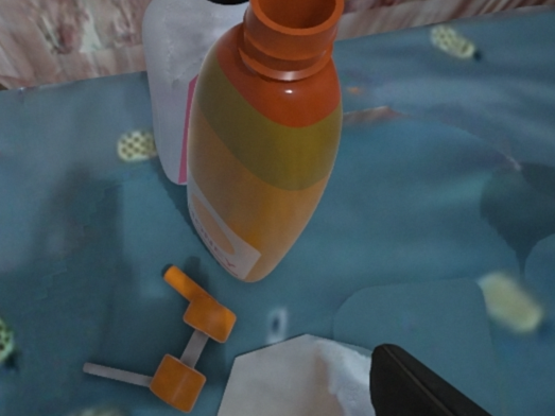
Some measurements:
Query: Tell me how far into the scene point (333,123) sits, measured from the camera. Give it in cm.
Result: 13.2 centimetres.
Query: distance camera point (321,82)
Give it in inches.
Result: 4.8 inches.
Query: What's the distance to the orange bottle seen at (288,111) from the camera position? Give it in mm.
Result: 121 millimetres.
